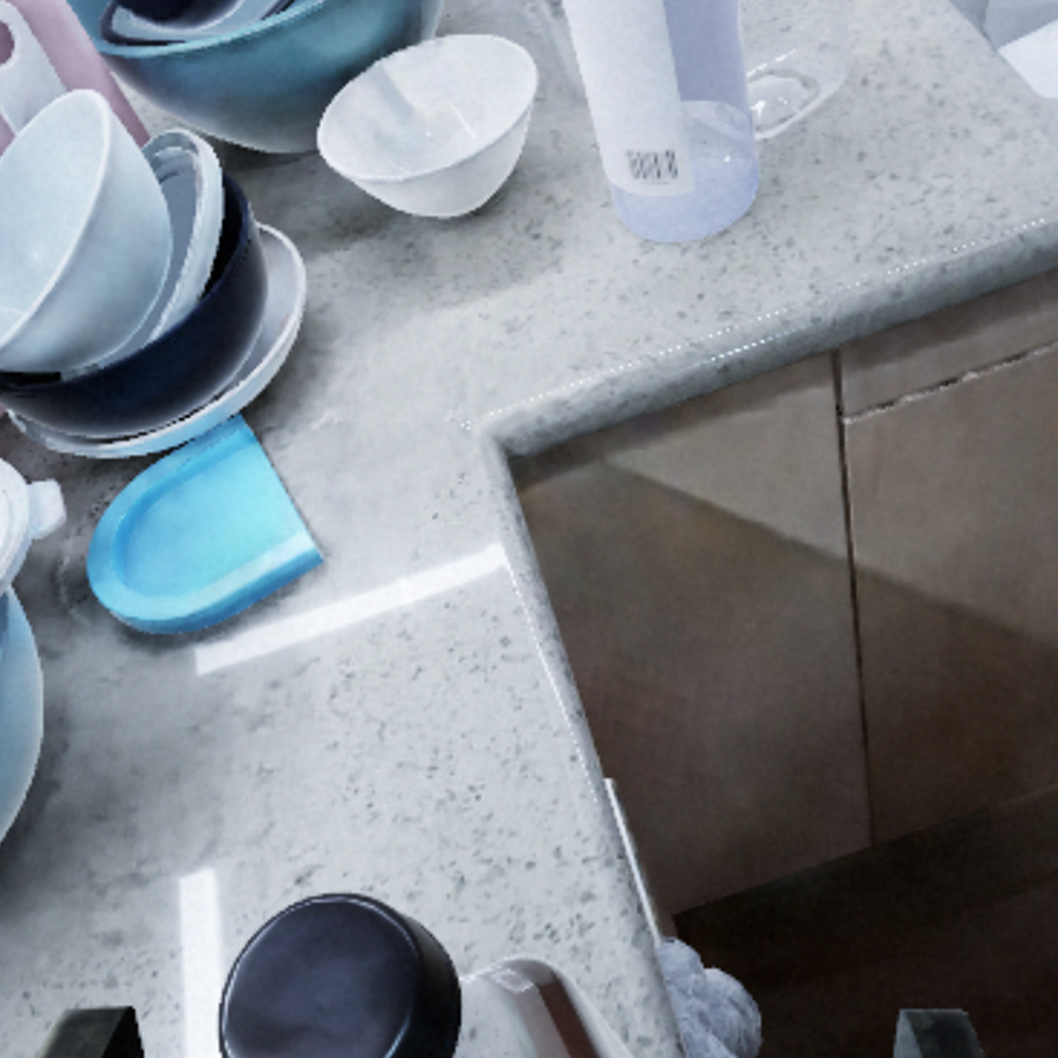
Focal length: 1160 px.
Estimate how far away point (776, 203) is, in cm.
62.3
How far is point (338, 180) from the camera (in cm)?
73.4
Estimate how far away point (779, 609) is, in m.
0.813
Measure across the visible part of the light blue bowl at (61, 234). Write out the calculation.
Physical size ≈ 12.8 cm
Edge pixels: (4, 371), (125, 129)
Size in the image = √((125 − 4)² + (371 − 129)²) = 271 px
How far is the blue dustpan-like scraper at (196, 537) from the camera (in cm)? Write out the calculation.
Physical size ≈ 10.3 cm
Edge pixels: (97, 596), (283, 487)
Size in the image = √((283 − 97)² + (596 − 487)²) = 216 px
Distance = focal length × physical size ÷ size in the image = 1160 × 10.3 ÷ 216 = 55.3 cm
